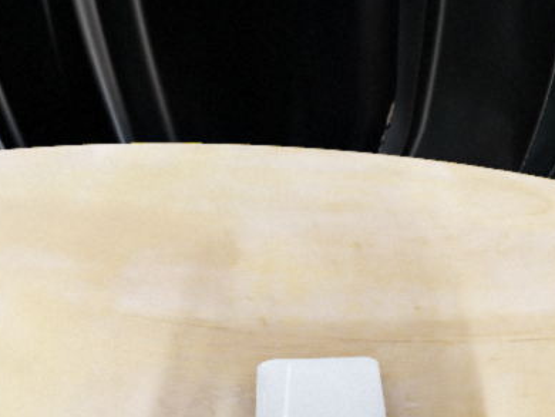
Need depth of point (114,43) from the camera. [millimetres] Point (114,43) lies at roughly 234 mm from the camera.
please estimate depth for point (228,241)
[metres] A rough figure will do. The depth of point (228,241) is 0.18 m.
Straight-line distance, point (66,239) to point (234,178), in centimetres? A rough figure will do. distance from point (66,239) to point (234,178) is roughly 11 cm
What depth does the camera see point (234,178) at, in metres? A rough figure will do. From the viewpoint of this photo, point (234,178) is 0.23 m away.
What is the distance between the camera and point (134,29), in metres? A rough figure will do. In this image, the depth of point (134,29) is roughly 0.23 m.
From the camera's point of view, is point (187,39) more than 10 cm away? yes
